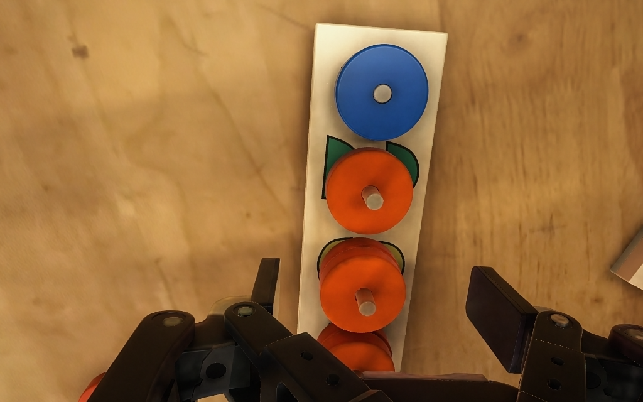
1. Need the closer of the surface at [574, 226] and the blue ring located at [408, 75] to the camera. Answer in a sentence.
Of the surface at [574, 226] and the blue ring located at [408, 75], the one in front from the camera's view is the blue ring located at [408, 75].
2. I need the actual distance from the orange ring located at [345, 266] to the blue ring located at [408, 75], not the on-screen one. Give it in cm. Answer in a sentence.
The actual distance between the orange ring located at [345, 266] and the blue ring located at [408, 75] is close to 7.9 cm.
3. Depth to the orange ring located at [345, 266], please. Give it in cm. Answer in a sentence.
The camera is separated from the orange ring located at [345, 266] by 16.9 cm.
